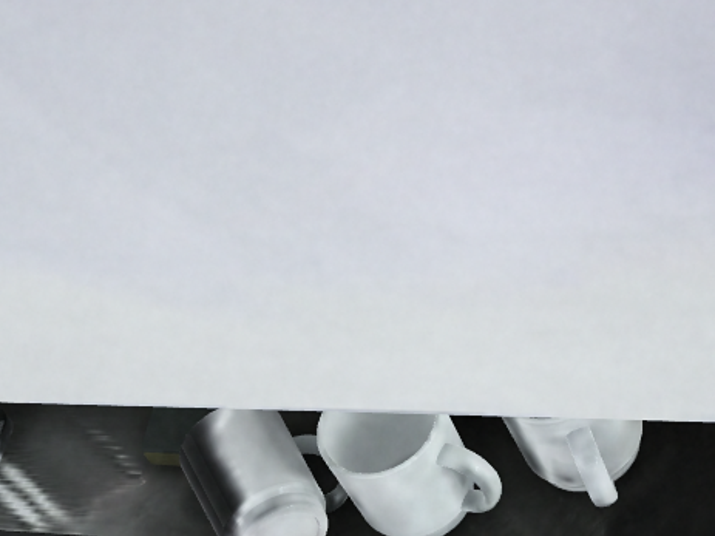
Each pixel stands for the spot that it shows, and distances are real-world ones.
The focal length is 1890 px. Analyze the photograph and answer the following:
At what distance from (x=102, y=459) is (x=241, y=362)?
67.2cm

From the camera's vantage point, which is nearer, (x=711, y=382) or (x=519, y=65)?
(x=519, y=65)

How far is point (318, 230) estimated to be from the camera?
0.582 metres

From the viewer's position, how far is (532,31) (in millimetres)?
487

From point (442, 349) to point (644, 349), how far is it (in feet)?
0.225

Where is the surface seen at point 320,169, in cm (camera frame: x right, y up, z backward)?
(-1.1, 2.9, -55.6)

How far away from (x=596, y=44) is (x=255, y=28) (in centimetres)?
9.3

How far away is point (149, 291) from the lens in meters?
0.634

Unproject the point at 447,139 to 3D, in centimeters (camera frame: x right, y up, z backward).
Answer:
(2.5, 3.6, -53.0)

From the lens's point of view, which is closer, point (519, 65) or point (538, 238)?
point (519, 65)

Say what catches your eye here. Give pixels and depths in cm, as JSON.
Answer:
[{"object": "white tilted mug", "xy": [230, 482], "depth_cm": 116.6}]

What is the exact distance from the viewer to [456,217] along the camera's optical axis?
0.558 meters

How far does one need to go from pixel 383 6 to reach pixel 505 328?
14.2 centimetres

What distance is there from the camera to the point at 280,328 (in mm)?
632

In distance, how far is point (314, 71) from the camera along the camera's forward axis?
0.521 metres

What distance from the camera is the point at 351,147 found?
1.786 ft

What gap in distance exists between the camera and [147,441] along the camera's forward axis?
127.7 cm
